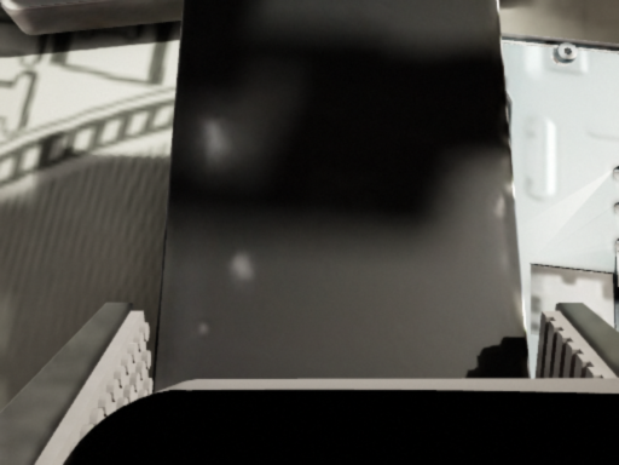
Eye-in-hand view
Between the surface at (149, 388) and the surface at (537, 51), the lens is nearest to the surface at (149, 388).
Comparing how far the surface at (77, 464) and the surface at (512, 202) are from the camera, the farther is the surface at (512, 202).
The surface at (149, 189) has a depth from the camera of two hundred six millimetres.
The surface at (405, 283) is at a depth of one hundred thirty-three millimetres.
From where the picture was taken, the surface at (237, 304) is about one hundred thirty millimetres away.
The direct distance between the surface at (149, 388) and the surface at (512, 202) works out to seventy-six millimetres.
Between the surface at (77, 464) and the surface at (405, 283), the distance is one hundred eighteen millimetres.
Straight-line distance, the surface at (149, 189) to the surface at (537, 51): one hundred seventeen millimetres.
